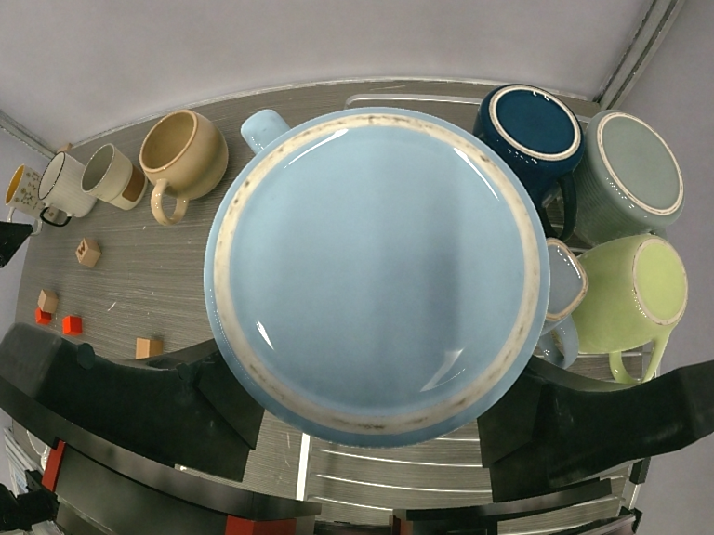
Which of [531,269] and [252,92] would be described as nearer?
[531,269]

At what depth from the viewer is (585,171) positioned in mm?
184

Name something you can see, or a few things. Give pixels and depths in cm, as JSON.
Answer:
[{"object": "light blue cup", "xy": [321, 241], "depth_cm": 8.4}, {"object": "metal dish rack", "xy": [306, 464], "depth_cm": 20.8}, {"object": "cream cup", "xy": [104, 172], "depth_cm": 36.0}, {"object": "tan cup", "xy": [201, 153], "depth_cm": 29.7}, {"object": "white cup", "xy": [62, 191], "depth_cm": 34.2}]

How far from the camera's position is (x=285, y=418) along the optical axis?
0.074 metres

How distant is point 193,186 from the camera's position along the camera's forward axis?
1.032 feet

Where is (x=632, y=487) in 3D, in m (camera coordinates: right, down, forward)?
(0.241, 0.193, 0.154)

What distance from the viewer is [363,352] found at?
3.04 inches

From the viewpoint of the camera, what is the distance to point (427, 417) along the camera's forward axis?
0.234 feet

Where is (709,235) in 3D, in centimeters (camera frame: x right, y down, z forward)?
(36.1, -3.3, 17.8)

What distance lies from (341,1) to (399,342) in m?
0.391

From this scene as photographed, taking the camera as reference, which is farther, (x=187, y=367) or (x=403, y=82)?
(x=403, y=82)

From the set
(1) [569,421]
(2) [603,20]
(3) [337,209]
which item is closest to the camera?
(1) [569,421]

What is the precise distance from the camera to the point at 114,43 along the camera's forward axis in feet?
0.966

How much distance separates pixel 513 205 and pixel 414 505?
29.8 centimetres

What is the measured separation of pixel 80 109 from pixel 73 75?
0.112 metres

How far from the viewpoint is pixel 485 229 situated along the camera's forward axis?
8.1 centimetres

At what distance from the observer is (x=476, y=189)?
0.274 ft

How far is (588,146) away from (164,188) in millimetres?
388
